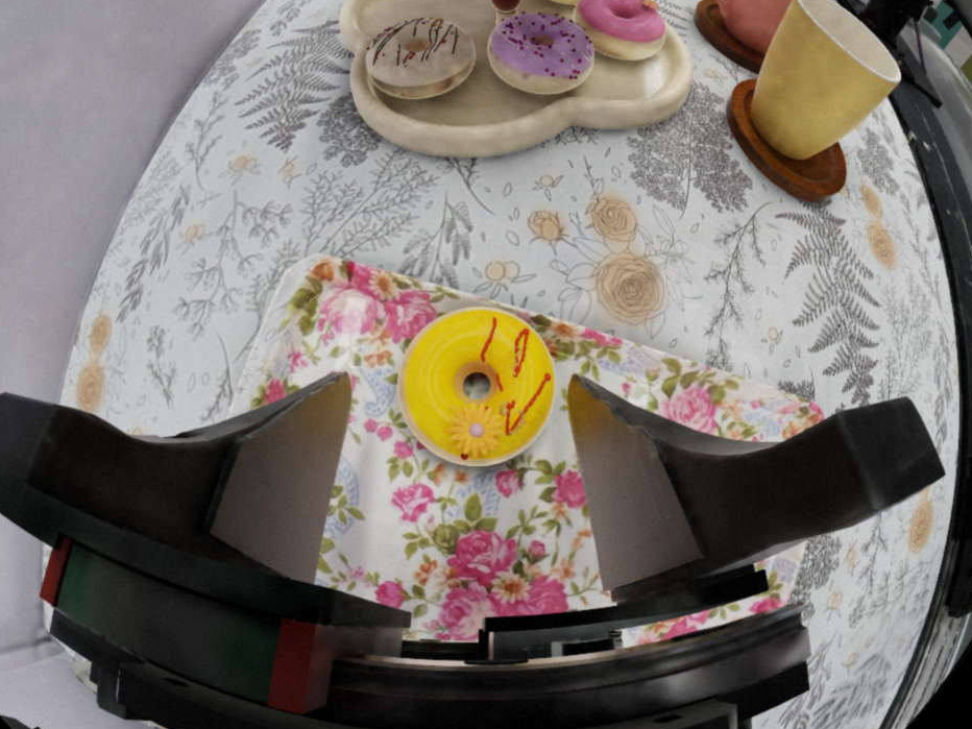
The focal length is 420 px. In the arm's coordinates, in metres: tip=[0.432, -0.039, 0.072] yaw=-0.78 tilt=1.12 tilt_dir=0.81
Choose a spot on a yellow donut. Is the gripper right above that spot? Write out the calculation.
Yellow donut: pixel (503, 360)
Spot straight below the gripper: (465, 390)
Gap right in the picture ≈ 0.016 m
Gap up in the picture ≈ 0.009 m
Picture right, in the arm's axes = (cos(yaw), sin(yaw)) = (cos(-0.78), sin(-0.78)) = (0.711, -0.703)
Picture up, in the arm's axes = (-sin(yaw), cos(yaw)) = (0.703, 0.711)
Move = gap right · picture right + gap up · picture up = 0.016 · (0.711, -0.703) + 0.009 · (0.703, 0.711) = (0.018, -0.005) m
New position = tip + move = (0.432, -0.039) + (0.018, -0.005) = (0.450, -0.044) m
Length of the move = √(0.018² + (-0.005)²) = 0.019 m
Lined up (within 0.02 m)? 0.019 < 0.02, so yes
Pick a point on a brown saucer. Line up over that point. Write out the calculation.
Brown saucer: pixel (810, 178)
Spot straight below the gripper: (465, 390)
Gap right in the picture ≈ 0.243 m
Gap up in the picture ≈ 0.131 m
Picture right, in the arm's axes = (cos(yaw), sin(yaw)) = (cos(-0.78), sin(-0.78)) = (0.711, -0.703)
Picture up, in the arm's axes = (-sin(yaw), cos(yaw)) = (0.703, 0.711)
Move = gap right · picture right + gap up · picture up = 0.243 · (0.711, -0.703) + 0.131 · (0.703, 0.711) = (0.265, -0.078) m
New position = tip + move = (0.432, -0.039) + (0.265, -0.078) = (0.697, -0.117) m
Length of the move = √(0.265² + (-0.078)²) = 0.276 m
Lined up already (within 0.02 m)? 0.276 ≥ 0.02, so no
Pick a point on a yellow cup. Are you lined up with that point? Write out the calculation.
Yellow cup: pixel (801, 103)
Spot straight below the gripper: (465, 390)
Gap right in the picture ≈ 0.205 m
Gap up in the picture ≈ 0.148 m
Picture right, in the arm's axes = (cos(yaw), sin(yaw)) = (cos(-0.78), sin(-0.78)) = (0.711, -0.703)
Picture up, in the arm's axes = (-sin(yaw), cos(yaw)) = (0.703, 0.711)
Move = gap right · picture right + gap up · picture up = 0.205 · (0.711, -0.703) + 0.148 · (0.703, 0.711) = (0.250, -0.039) m
New position = tip + move = (0.432, -0.039) + (0.250, -0.039) = (0.682, -0.078) m
Length of the move = √(0.250² + (-0.039)²) = 0.253 m
Lined up (within 0.02 m)? 0.253 ≥ 0.02, so no
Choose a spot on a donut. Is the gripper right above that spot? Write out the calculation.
Donut: pixel (418, 49)
Spot straight below the gripper: (465, 390)
Gap right in the picture ≈ -0.029 m
Gap up in the picture ≈ 0.219 m
Picture right, in the arm's axes = (cos(yaw), sin(yaw)) = (cos(-0.78), sin(-0.78)) = (0.711, -0.703)
Picture up, in the arm's axes = (-sin(yaw), cos(yaw)) = (0.703, 0.711)
Move = gap right · picture right + gap up · picture up = -0.029 · (0.711, -0.703) + 0.219 · (0.703, 0.711) = (0.133, 0.176) m
New position = tip + move = (0.432, -0.039) + (0.133, 0.176) = (0.565, 0.137) m
Length of the move = √(0.133² + 0.176²) = 0.221 m
Lined up (within 0.02 m)? 0.221 ≥ 0.02, so no
